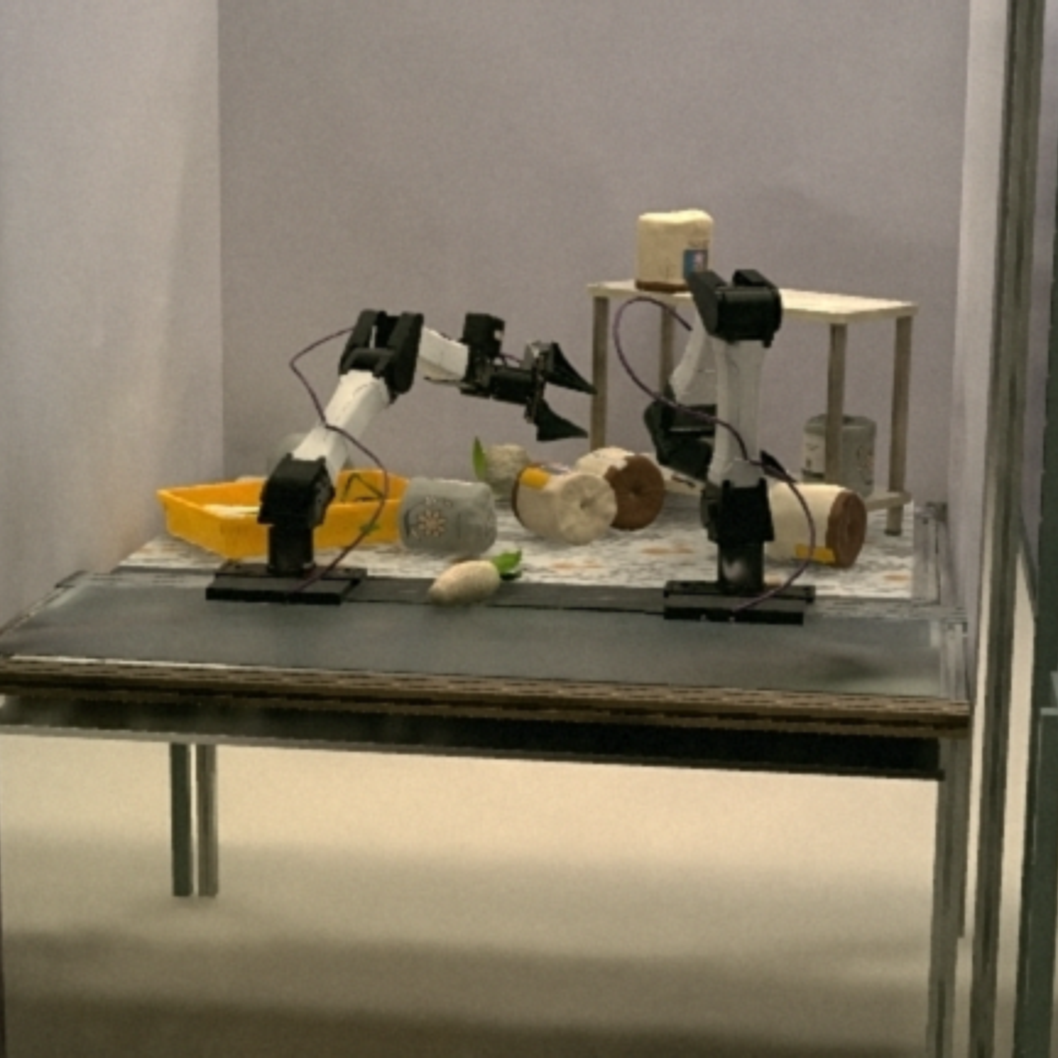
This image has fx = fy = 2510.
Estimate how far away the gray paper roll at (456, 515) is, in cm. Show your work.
Real size ≈ 14.6 cm
Opposite edges: (396, 515), (497, 515)
Size in pixels = 497 - 396 = 101 px
Distance from the camera = focal length × real size / size in pixels = 2510 × 14.6 / 101 = 362.8 cm
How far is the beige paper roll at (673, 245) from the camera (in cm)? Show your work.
Real size ≈ 11.7 cm
Opposite edges: (672, 291), (675, 213)
Size in pixels = √((675 - 672)² + (291 - 213)²) = 78 px
Distance from the camera = focal length × real size / size in pixels = 2510 × 11.7 / 78 = 376.5 cm
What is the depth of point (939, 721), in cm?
284.3
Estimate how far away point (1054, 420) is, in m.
2.952
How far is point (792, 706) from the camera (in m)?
2.863
